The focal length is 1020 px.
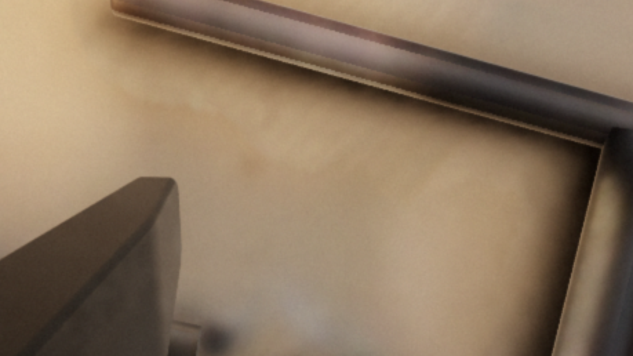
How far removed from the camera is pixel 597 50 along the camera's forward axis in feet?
0.64

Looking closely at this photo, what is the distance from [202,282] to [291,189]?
25mm

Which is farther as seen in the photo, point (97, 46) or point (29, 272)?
point (97, 46)

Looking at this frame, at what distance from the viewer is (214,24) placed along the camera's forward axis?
0.611ft

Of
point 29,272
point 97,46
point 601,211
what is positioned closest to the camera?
point 29,272

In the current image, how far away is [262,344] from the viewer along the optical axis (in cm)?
19.9

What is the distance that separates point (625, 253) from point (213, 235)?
0.254 ft

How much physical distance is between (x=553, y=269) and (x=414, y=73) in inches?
1.87

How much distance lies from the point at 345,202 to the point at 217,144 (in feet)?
0.09

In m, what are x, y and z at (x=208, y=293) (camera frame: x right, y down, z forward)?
(-0.021, 0.022, 0.199)

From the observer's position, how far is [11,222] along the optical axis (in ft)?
0.67

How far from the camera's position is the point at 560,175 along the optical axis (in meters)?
0.20

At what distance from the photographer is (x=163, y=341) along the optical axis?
0.10 meters

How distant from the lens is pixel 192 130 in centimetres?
20.0

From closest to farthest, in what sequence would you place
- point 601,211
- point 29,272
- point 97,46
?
point 29,272 < point 601,211 < point 97,46

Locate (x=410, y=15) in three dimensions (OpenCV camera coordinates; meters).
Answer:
(0.018, -0.031, 0.198)

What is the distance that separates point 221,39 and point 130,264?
104 mm

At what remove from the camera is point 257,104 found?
0.655 ft

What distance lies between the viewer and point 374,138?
0.650 ft

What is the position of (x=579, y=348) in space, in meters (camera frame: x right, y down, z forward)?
(0.047, 0.030, 0.181)

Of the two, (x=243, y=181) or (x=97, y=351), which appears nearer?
(x=97, y=351)

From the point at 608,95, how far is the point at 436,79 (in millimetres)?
32
